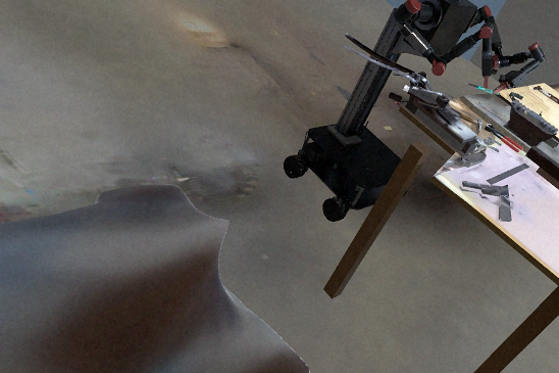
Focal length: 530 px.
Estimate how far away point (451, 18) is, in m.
2.790
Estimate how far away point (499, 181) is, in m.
2.259
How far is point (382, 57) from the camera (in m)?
2.513
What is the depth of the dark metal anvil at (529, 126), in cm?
259.2
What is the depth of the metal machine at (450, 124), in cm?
231.3
